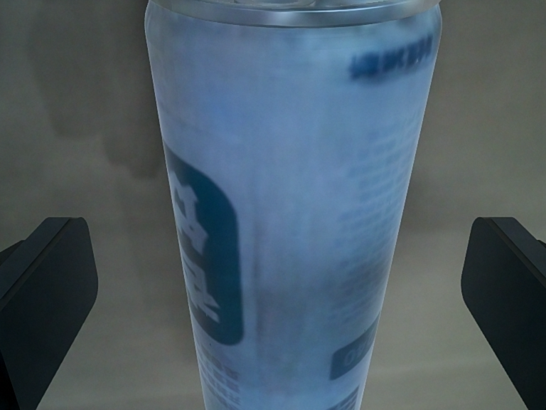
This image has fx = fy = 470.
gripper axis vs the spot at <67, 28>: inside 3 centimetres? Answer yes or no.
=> no
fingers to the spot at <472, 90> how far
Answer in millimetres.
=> 64 millimetres away.
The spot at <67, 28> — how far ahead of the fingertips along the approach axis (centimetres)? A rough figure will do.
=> Approximately 2 centimetres.
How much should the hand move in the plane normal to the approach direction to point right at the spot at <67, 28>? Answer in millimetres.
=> Move the gripper 51 millimetres left and 46 millimetres up.
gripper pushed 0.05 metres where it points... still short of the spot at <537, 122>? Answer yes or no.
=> no
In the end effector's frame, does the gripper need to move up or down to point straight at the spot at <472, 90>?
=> In gripper coordinates, the vertical direction toward the spot at <472, 90> is up.
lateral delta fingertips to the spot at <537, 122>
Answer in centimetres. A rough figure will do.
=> Looks like 7 centimetres right.
